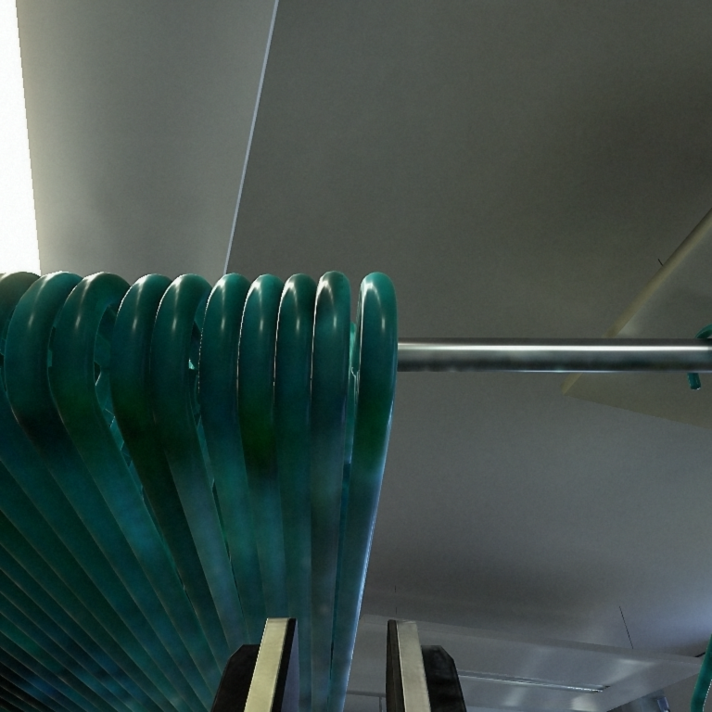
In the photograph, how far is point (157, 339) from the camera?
0.416 ft

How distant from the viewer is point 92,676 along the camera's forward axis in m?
0.278

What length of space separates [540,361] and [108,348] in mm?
302

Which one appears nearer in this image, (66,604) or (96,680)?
(66,604)

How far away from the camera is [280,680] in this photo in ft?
0.347

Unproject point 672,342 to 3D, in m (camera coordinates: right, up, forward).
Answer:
(0.227, 0.010, 0.407)

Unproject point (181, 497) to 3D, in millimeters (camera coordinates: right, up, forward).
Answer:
(-48, -39, 155)

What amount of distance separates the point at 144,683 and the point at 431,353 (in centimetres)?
25.9

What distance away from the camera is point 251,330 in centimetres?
12.7

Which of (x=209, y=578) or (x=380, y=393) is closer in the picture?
(x=380, y=393)

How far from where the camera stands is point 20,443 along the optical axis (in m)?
0.141

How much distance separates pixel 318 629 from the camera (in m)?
0.225

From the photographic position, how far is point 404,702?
0.100 m

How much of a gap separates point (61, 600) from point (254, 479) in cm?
11.3

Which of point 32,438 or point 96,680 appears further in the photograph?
point 96,680

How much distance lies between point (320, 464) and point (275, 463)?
12 mm

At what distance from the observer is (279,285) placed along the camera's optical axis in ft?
0.459
